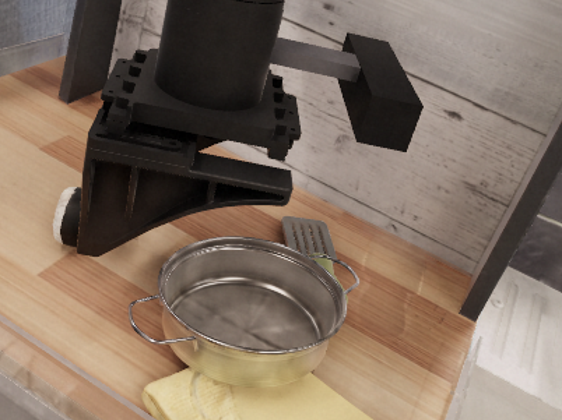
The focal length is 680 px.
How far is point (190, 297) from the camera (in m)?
0.378
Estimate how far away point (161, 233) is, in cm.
42.3
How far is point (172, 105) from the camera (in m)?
0.324
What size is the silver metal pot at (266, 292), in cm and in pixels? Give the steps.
Actual size ≈ 9.5 cm
Edge pixels: (159, 274), (329, 340)
Size in the image = √((329 - 159)² + (340 - 274)²) = 182 px
